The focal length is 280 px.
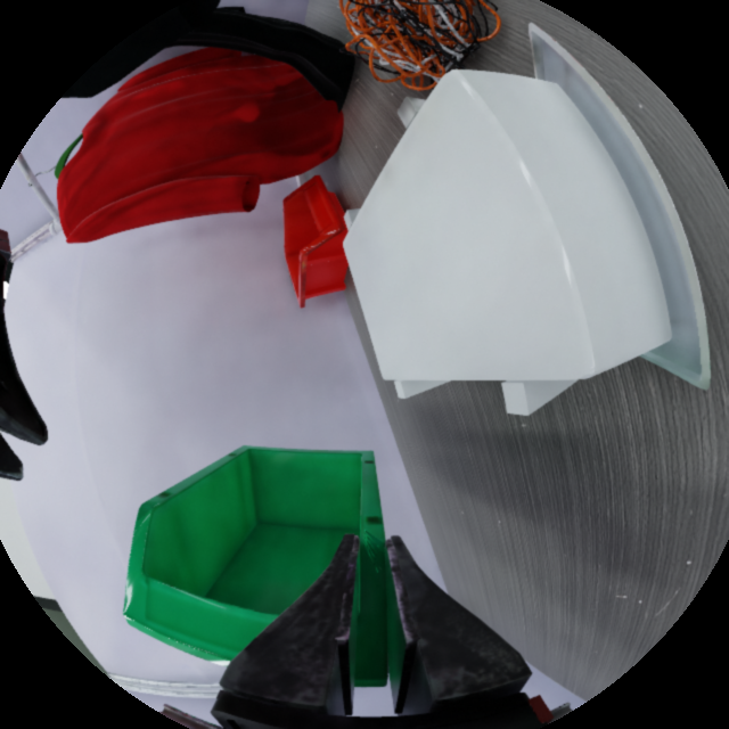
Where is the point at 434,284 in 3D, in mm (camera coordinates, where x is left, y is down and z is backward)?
(-26, -30, -100)

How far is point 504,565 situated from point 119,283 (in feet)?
2.579

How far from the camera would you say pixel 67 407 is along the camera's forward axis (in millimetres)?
323

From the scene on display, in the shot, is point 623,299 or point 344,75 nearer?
point 623,299

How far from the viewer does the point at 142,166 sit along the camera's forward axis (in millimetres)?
209

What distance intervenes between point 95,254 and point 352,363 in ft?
2.173

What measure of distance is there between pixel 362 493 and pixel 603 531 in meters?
0.161

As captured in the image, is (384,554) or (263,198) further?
(263,198)

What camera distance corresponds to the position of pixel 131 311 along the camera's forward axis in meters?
0.401

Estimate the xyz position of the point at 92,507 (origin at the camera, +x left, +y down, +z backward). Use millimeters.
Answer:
(519, 273, -298)

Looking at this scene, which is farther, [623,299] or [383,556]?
[383,556]

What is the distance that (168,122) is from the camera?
0.697ft

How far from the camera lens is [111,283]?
39.7cm

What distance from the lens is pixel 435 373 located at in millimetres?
119

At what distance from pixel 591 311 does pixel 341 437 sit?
43.6 cm

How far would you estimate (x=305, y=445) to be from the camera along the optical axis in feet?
1.433

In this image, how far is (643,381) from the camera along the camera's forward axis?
0.273 feet
